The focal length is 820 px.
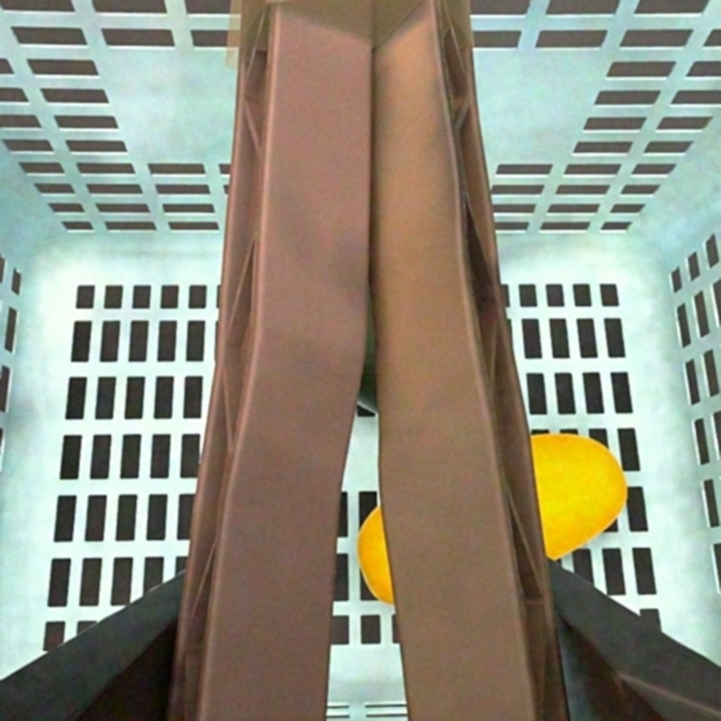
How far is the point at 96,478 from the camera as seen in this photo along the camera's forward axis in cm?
42.9

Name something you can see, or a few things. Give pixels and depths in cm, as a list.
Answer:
- light blue basket (364,161): 8.8 cm

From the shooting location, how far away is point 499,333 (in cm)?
9.0

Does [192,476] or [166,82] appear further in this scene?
[192,476]

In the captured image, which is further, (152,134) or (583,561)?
(583,561)

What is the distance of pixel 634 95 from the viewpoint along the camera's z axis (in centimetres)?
49.3

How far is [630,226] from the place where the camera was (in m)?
0.411

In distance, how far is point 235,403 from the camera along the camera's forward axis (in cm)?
8.3

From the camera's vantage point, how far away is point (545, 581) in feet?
0.276

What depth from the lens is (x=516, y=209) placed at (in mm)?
472

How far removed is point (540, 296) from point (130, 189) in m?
0.242

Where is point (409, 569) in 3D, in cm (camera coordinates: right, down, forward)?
(0.5, 2.1, 8.1)

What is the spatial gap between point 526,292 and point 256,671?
0.403 m

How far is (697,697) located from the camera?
0.065 m

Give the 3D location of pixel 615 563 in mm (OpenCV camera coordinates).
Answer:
(131, 104, 419)

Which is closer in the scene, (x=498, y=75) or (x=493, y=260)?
(x=493, y=260)

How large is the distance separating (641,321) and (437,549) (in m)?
0.365

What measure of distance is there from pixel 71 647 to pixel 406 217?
53mm
